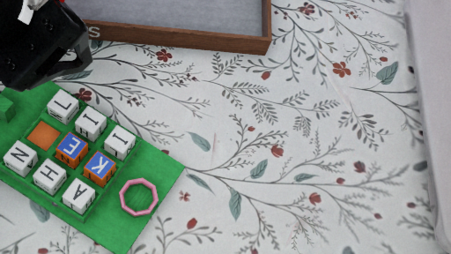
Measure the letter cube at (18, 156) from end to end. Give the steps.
True size: about 2.5 cm
Opposite edges: (9, 149), (32, 167)
Size in the image = sqrt((32 - 9)^2 + (167 - 149)^2) = 29 px
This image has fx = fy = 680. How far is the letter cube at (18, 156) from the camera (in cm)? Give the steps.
Distance from the camera = focal length * true size / size in the image = 680 * 2.5 / 29 = 58.6 cm
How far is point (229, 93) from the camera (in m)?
0.658
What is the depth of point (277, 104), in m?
0.663
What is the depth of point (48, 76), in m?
0.516
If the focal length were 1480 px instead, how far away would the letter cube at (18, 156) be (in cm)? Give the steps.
Distance from the camera = focal length * true size / size in the image = 1480 * 2.5 / 29 = 127.6 cm
